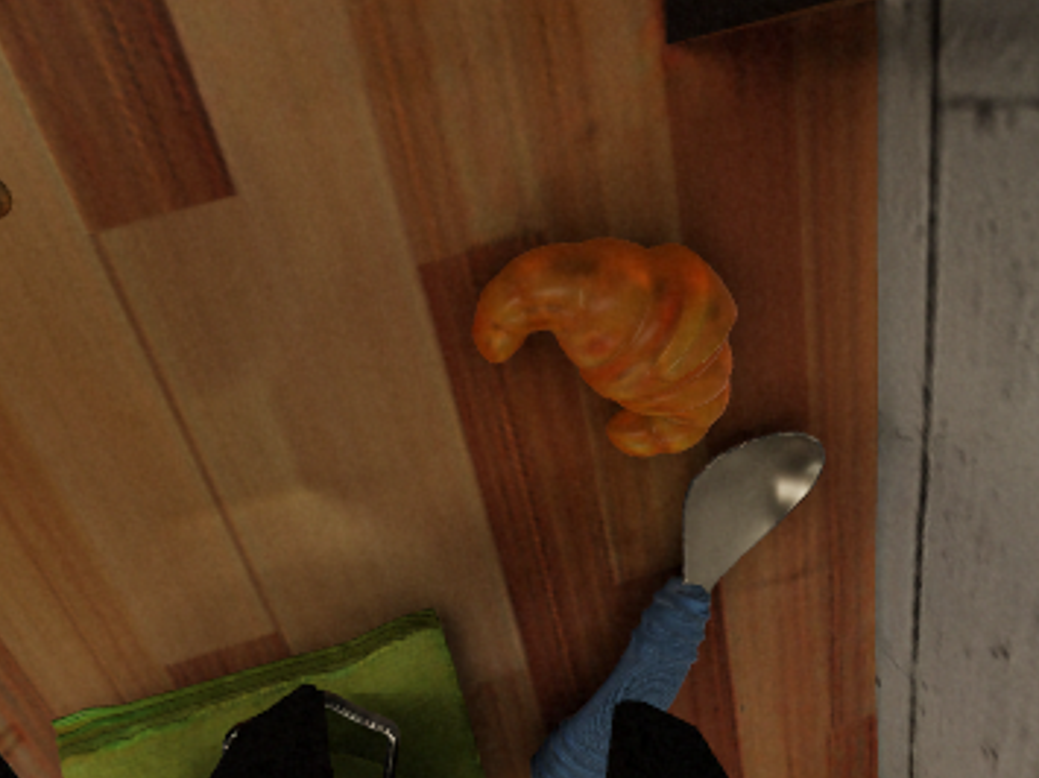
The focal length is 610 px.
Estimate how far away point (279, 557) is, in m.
0.147
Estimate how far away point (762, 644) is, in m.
0.182
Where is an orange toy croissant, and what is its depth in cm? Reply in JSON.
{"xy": [595, 308], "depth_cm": 11.5}
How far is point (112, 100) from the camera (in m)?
0.111
